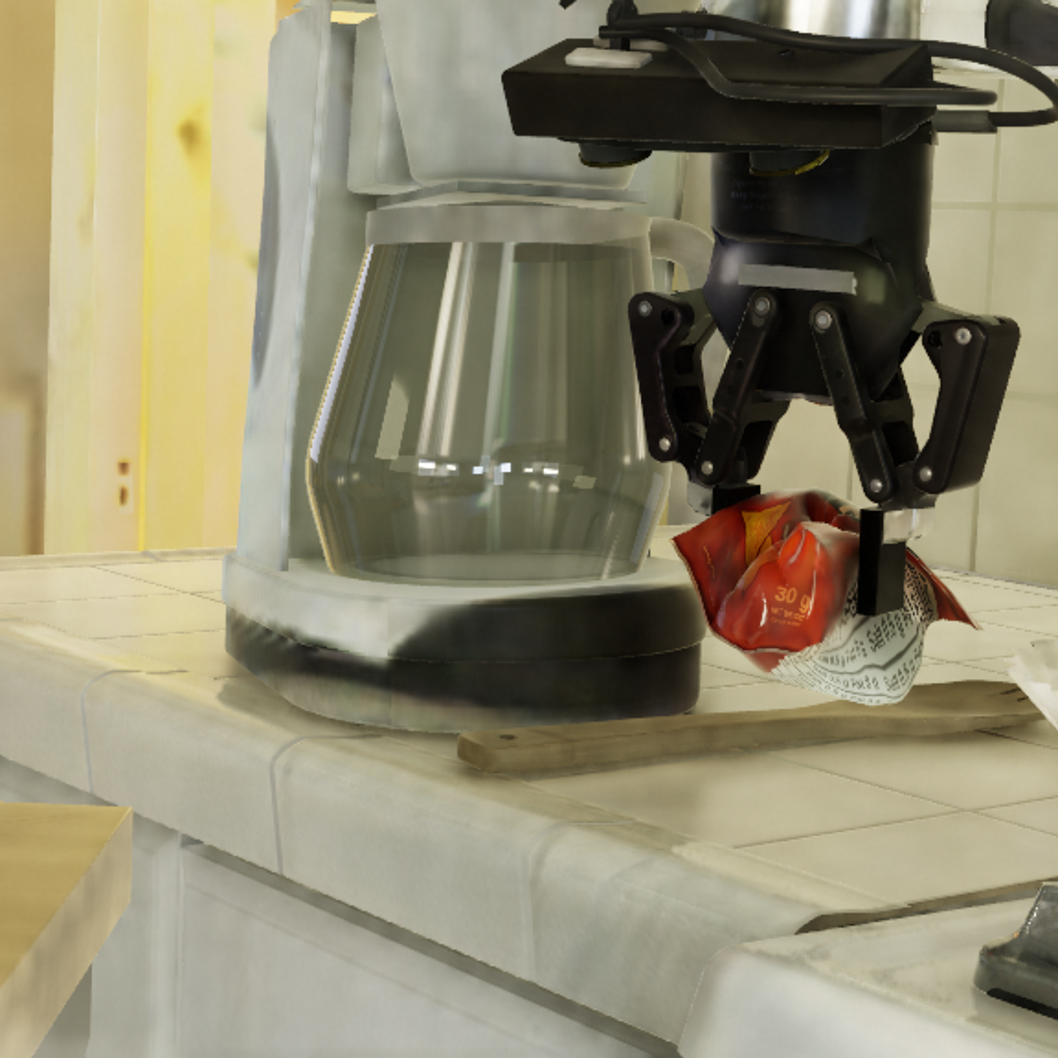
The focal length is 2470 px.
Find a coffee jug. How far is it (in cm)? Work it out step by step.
Pixel: (443, 416)
Endpoints: (466, 587), (537, 202)
Span in pixels = √((537 - 466)² + (587 - 202)²) = 391 px
Actual span ≈ 15.2 cm
Depth = focal length × actual span / span in pixels = 2470 × 15.2 / 391 = 96.0 cm
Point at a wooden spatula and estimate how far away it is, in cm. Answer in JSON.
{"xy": [755, 730], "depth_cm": 94.7}
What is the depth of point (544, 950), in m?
0.791
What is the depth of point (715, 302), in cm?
84.4
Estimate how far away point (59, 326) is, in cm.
237.7
